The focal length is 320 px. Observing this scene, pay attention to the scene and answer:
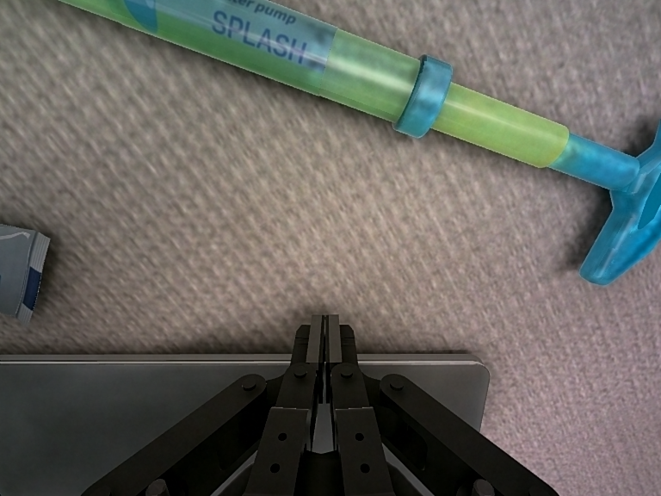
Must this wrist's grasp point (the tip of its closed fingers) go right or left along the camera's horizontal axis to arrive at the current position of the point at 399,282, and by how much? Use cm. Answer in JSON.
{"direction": "right", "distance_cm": 4.1}

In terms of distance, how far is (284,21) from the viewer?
11.5 cm

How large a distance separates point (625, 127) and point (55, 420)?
33.8 cm

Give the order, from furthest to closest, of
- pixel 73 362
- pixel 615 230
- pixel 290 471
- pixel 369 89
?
pixel 73 362
pixel 615 230
pixel 369 89
pixel 290 471

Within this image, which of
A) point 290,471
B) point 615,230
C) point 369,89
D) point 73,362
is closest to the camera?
point 290,471

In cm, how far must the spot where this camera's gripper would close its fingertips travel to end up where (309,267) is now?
3.8

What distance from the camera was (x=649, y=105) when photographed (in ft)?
0.48

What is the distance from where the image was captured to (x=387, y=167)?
157 millimetres

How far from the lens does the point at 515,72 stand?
14.4 cm

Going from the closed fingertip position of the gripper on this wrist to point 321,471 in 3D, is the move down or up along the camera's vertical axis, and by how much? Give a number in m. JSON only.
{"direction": "down", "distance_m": 0.017}

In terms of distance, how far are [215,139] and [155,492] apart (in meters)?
0.13

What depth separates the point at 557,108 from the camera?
0.15 meters

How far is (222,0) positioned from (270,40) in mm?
20

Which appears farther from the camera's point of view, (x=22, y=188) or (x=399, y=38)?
(x=22, y=188)

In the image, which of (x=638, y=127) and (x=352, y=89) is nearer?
(x=352, y=89)

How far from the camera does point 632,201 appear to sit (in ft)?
0.46

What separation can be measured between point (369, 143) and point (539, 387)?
18.0cm

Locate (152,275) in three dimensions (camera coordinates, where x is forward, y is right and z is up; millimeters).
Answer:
(176, -97, -15)

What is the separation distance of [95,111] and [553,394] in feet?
0.97

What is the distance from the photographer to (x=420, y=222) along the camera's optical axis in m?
0.17

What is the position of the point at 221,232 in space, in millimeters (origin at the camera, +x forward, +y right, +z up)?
(168, -56, 8)

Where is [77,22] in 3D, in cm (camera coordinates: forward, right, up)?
(13.8, -10.8, 9.6)

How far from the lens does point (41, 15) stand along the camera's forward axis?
137 mm

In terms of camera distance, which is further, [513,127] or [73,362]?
[73,362]

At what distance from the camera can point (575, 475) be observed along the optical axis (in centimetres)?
22.4

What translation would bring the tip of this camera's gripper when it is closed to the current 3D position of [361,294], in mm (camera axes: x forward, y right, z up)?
(18, 20, 19)

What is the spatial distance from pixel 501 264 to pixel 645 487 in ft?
0.70
